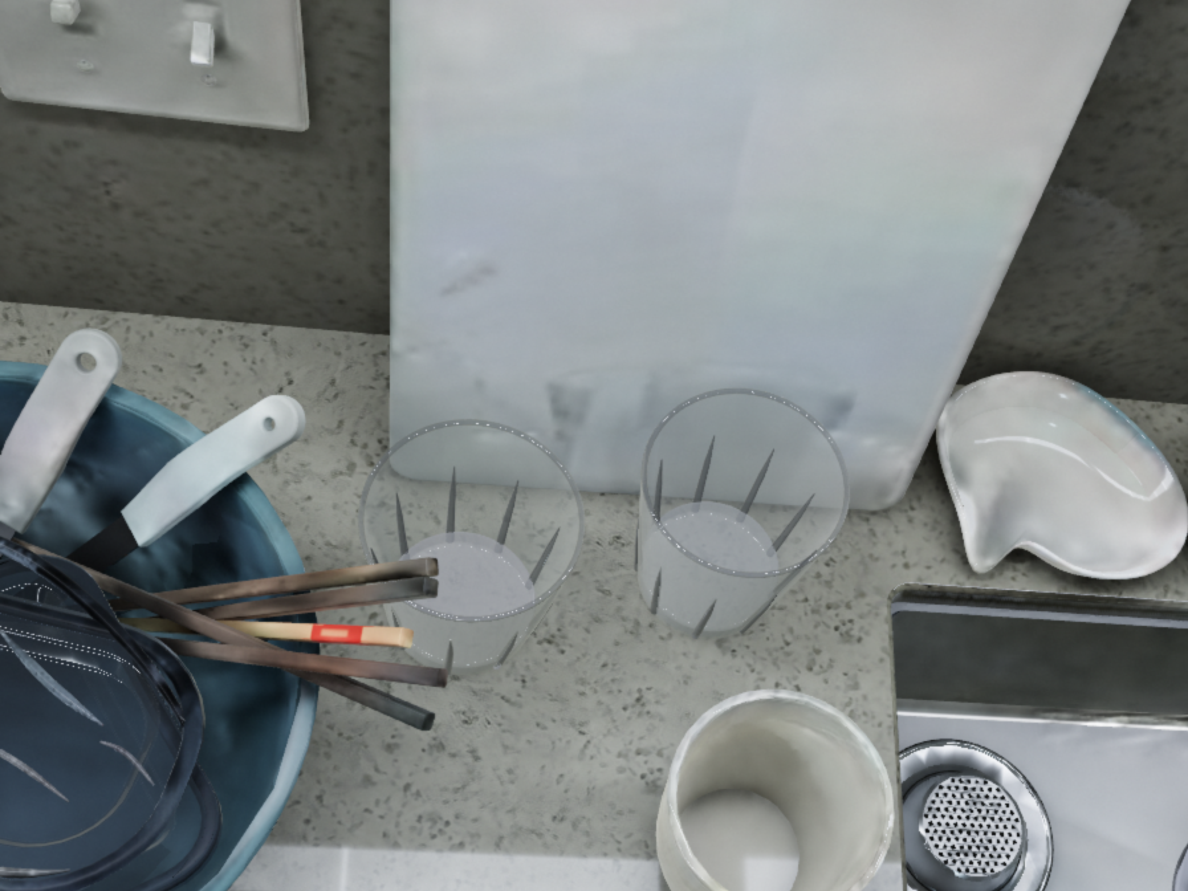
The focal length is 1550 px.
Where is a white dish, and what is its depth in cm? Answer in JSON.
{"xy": [1070, 455], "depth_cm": 80.2}
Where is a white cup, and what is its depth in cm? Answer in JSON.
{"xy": [759, 806], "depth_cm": 70.1}
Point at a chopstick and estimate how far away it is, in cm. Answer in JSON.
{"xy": [259, 659], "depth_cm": 57.4}
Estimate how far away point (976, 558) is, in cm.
76.4
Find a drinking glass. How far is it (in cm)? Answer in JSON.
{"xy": [743, 548], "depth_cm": 74.3}
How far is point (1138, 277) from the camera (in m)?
0.724
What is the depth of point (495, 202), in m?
0.596
